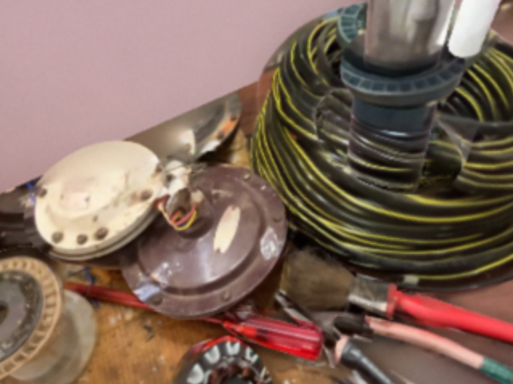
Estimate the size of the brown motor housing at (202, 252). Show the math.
Real size ≈ 18.7 cm
Edge pixels: (167, 316), (247, 170)
Size in the image = √((247 − 167)² + (316 − 170)²) = 166 px
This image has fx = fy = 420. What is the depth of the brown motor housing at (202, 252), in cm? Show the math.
Distance = focal length × real size / size in the image = 420 × 18.7 / 166 = 47.3 cm
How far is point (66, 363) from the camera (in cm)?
43.9
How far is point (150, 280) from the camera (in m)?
0.435
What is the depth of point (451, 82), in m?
0.356
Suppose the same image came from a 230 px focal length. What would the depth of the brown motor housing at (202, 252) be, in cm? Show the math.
Distance = focal length × real size / size in the image = 230 × 18.7 / 166 = 25.9 cm
